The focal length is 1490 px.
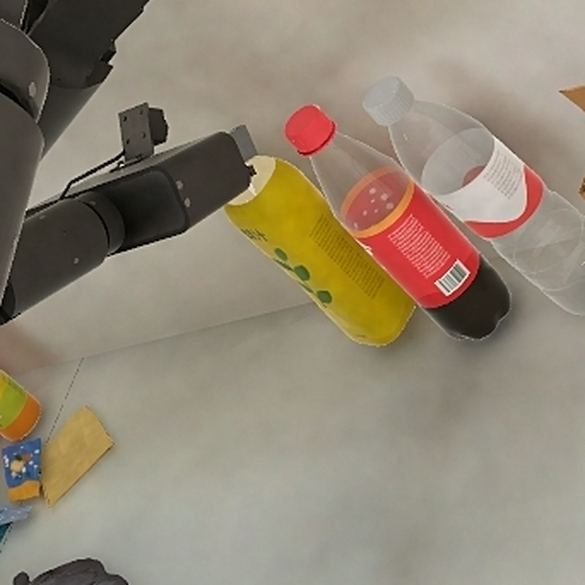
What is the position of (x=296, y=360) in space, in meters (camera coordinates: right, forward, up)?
(0.003, 1.236, -0.055)

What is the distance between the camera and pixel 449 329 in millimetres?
1098

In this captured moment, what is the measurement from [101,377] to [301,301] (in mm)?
243

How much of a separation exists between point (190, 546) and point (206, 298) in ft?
0.77

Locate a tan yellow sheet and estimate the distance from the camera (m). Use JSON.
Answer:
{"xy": [55, 478], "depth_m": 1.351}

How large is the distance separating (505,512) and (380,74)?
1.002ft

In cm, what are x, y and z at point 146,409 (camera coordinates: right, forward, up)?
(-13.0, 133.2, -10.3)

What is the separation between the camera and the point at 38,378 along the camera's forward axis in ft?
4.88

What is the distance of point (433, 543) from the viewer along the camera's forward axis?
1.02 meters

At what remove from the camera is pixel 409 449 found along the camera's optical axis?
42.78 inches

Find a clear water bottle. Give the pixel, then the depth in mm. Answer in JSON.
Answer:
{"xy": [449, 137], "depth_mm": 961}

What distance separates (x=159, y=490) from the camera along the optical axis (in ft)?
4.09

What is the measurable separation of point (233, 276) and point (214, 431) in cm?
13.2

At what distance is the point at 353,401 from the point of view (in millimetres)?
1159

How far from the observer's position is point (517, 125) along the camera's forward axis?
1029 millimetres

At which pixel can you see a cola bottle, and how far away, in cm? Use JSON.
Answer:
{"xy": [375, 209], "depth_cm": 101.6}

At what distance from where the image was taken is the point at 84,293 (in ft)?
4.46
